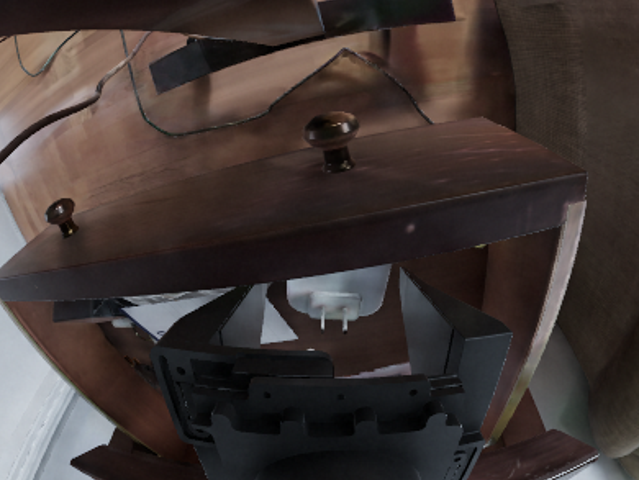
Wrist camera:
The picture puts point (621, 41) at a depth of 20.1 centimetres.
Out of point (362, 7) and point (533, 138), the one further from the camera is point (533, 138).
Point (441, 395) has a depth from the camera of 7.7 centimetres.
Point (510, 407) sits 16.6 centimetres from the camera.
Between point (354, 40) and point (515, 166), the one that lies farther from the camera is point (354, 40).
